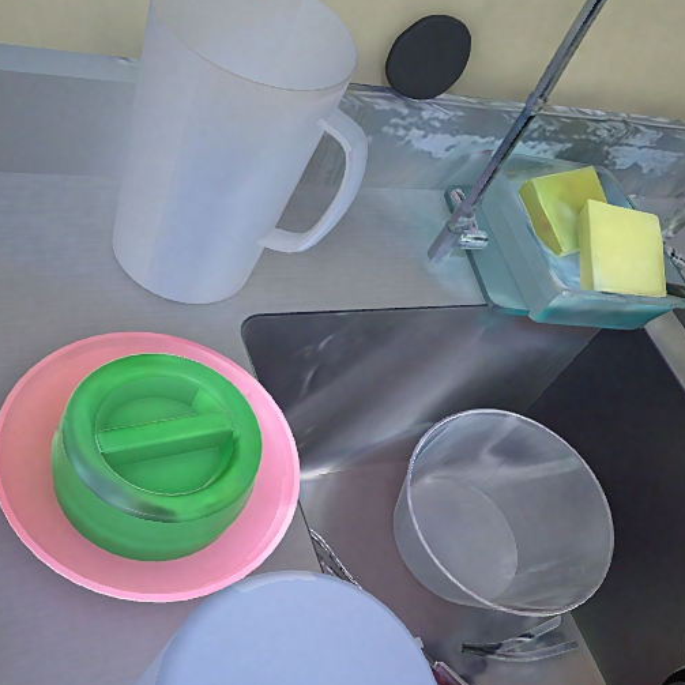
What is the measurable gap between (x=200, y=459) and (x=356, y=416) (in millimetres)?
377

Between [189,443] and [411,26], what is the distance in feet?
1.43

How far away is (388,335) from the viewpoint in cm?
79.2

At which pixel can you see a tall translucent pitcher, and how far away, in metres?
[192,210], 0.585 metres

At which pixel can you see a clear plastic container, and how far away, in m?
(475,518), 1.010 m

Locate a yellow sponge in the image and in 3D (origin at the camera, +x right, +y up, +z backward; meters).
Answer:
(636,247), at (0.290, 0.094, -0.824)

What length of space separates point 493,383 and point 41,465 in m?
0.56

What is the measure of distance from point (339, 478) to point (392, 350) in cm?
23.0

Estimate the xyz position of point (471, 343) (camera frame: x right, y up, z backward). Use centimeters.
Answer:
(13.3, -0.1, -86.1)

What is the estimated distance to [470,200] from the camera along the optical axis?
76.0 centimetres

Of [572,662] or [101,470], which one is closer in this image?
[101,470]

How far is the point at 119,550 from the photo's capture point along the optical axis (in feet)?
1.65

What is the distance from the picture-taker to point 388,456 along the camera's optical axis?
100.7 centimetres

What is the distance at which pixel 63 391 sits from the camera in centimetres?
56.1

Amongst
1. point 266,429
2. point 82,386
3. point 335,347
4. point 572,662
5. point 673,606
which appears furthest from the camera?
point 572,662

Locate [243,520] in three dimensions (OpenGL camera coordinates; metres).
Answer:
(-0.066, -0.119, -0.557)

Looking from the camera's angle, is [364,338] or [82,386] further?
[364,338]

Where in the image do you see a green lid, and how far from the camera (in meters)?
(172, 473), 0.520 meters

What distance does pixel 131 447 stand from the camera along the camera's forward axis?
1.637ft

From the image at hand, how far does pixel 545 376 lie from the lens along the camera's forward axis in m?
0.99

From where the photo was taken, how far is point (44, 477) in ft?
1.73

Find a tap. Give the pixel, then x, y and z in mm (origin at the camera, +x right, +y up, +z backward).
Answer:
(560, 59), at (168, 218, -645)
